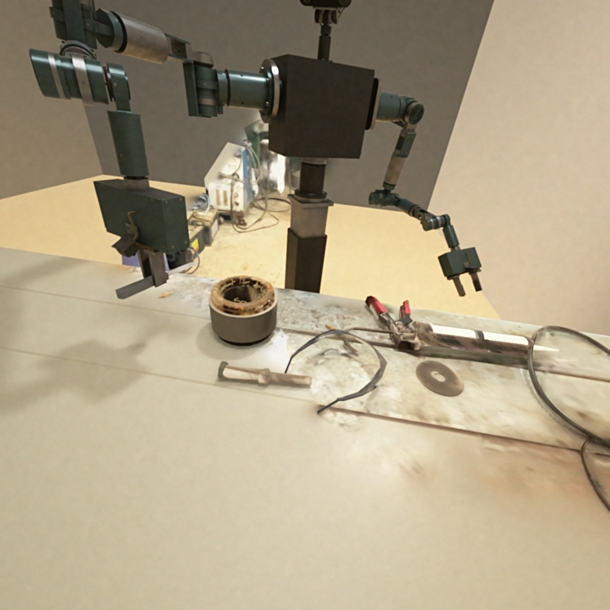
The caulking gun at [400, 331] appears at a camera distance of 25.6 inches.
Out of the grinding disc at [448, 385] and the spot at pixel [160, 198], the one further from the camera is the grinding disc at [448, 385].
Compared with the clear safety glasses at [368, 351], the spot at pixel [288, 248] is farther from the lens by 28.9 inches.
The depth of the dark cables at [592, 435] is 19.0 inches.
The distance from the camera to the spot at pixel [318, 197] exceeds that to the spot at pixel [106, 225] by 25.0 inches.
